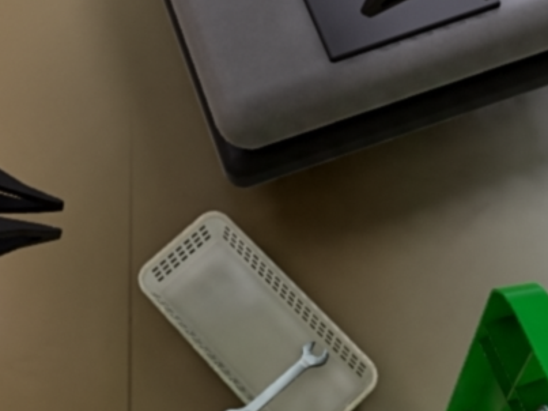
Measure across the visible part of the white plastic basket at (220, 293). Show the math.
Physical size ~ 12.9 cm
Opposite edges: (214, 370), (299, 288)
Apparent size = sqrt((299 - 214)**2 + (370 - 288)**2) = 118 px
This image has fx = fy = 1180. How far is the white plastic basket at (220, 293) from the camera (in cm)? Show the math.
Distance = focal length * physical size / apparent size = 1180 * 12.9 / 118 = 129.0 cm
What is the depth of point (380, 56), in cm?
128.8
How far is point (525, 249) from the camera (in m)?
1.361
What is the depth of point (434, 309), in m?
1.339
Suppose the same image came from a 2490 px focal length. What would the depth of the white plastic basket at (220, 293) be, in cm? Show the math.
Distance = focal length * physical size / apparent size = 2490 * 12.9 / 118 = 272.2 cm
